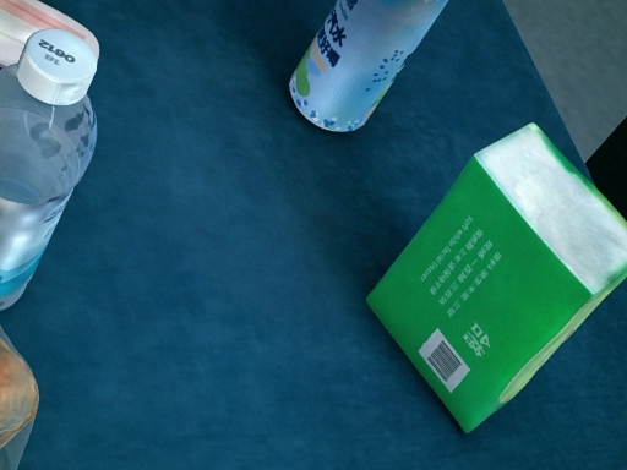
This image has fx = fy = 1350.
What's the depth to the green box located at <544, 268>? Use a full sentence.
From the viewpoint of this photo, the green box located at <544, 268> is 67 cm away.
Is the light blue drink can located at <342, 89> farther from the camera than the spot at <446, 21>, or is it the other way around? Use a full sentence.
Out of the light blue drink can located at <342, 89> and the spot at <446, 21>, the one further from the camera is the spot at <446, 21>.
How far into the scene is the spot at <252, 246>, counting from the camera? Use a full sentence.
The camera's distance to the spot at <252, 246> comes out to 77 cm.
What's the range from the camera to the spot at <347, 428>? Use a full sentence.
The estimated depth of the spot at <347, 428> from the camera is 72 cm.
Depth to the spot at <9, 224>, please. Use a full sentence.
Relative to the camera, the spot at <9, 224> sits at a depth of 60 cm.
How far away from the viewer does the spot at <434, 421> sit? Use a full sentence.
The spot at <434, 421> sits 75 cm from the camera.
